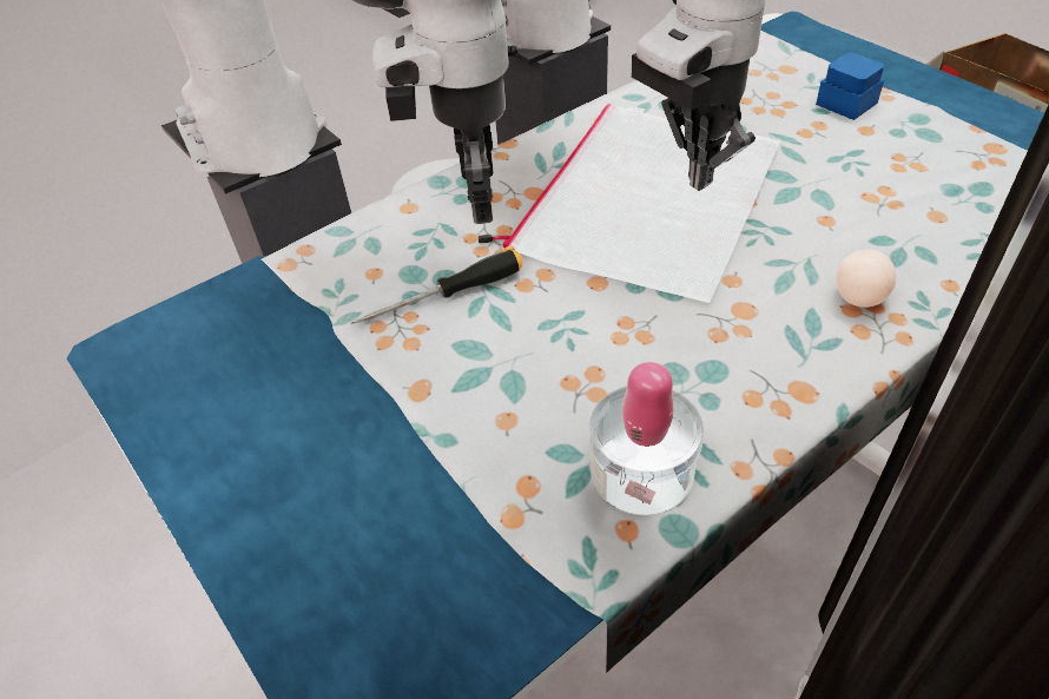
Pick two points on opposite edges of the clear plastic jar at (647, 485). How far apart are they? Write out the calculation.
Physical size ≈ 8.7 cm
Edges: (591, 478), (690, 491)
Size in pixels = √((690 − 591)² + (491 − 478)²) = 100 px
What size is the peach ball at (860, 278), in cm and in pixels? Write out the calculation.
Physical size ≈ 6.0 cm
Edges: (835, 278), (895, 278)
Size in pixels = 895 − 835 = 60 px
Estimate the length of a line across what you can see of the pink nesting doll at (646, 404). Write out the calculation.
Physical size ≈ 4.0 cm
Edges: (622, 404), (672, 404)
Size in pixels = 672 − 622 = 50 px
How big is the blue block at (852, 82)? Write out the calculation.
Physical size ≈ 8.4 cm
Edges: (840, 115), (862, 56)
Size in pixels = √((862 − 840)² + (115 − 56)²) = 63 px
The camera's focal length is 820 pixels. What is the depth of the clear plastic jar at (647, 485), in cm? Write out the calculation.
Depth = focal length × physical size ÷ size in pixels = 820 × 8.7 ÷ 100 = 71.3 cm
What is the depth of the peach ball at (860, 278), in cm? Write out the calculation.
Depth = focal length × physical size ÷ size in pixels = 820 × 6.0 ÷ 60 = 82.0 cm
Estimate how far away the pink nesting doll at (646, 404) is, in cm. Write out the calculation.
Depth = focal length × physical size ÷ size in pixels = 820 × 4.0 ÷ 50 = 65.6 cm
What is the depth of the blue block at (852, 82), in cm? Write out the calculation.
Depth = focal length × physical size ÷ size in pixels = 820 × 8.4 ÷ 63 = 109.3 cm
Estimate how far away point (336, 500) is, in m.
0.74
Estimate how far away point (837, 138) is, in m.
1.11
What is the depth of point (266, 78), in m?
1.01
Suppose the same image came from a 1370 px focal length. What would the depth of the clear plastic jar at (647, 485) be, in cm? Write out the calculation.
Depth = focal length × physical size ÷ size in pixels = 1370 × 8.7 ÷ 100 = 119.2 cm
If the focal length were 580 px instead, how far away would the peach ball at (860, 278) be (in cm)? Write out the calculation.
Depth = focal length × physical size ÷ size in pixels = 580 × 6.0 ÷ 60 = 58.0 cm
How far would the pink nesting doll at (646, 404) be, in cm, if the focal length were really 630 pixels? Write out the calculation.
Depth = focal length × physical size ÷ size in pixels = 630 × 4.0 ÷ 50 = 50.4 cm
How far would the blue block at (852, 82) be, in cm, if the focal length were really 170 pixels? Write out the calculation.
Depth = focal length × physical size ÷ size in pixels = 170 × 8.4 ÷ 63 = 22.7 cm
